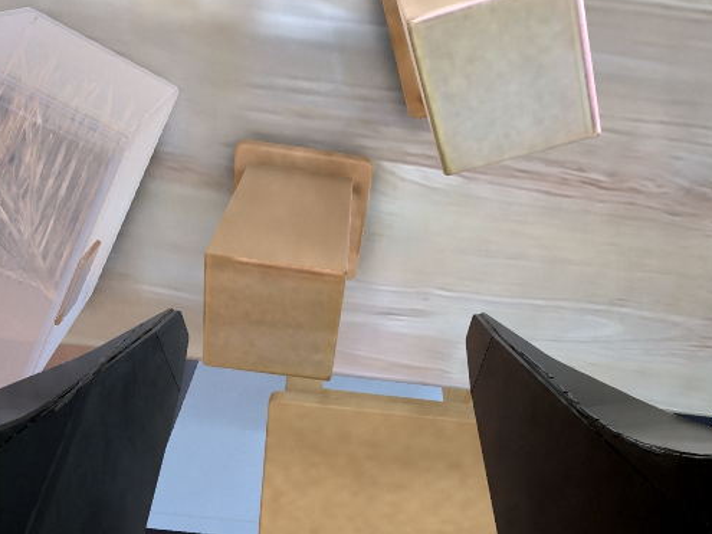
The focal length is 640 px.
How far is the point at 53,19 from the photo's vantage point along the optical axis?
239 millimetres

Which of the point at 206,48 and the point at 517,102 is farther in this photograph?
the point at 206,48

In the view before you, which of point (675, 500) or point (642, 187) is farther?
point (642, 187)

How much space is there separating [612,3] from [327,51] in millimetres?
105

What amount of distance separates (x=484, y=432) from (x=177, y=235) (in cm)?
18.6

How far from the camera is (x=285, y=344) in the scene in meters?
0.203

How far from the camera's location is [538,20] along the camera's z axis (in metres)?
0.157

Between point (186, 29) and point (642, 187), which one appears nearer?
point (186, 29)

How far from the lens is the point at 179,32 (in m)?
0.241

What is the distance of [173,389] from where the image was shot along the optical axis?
14.1cm

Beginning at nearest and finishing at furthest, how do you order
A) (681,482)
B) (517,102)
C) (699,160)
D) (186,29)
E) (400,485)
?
1. (681,482)
2. (517,102)
3. (186,29)
4. (699,160)
5. (400,485)

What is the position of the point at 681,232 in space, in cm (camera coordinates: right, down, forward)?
(14.0, -1.5, 27.6)

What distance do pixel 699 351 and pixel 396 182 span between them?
171 millimetres

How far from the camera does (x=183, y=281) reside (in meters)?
0.292

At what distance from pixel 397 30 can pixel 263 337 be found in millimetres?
119

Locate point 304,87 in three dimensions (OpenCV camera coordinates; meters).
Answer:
(-0.020, -0.070, 0.250)

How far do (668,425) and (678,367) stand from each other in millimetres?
260

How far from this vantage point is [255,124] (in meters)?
0.257

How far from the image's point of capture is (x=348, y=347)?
0.308 meters

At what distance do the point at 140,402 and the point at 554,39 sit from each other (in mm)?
127

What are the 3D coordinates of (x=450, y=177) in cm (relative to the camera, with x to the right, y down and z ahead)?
(3.9, -3.7, 26.6)

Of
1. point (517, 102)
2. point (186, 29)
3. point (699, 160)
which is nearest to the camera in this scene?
point (517, 102)

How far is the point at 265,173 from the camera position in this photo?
24.8 cm
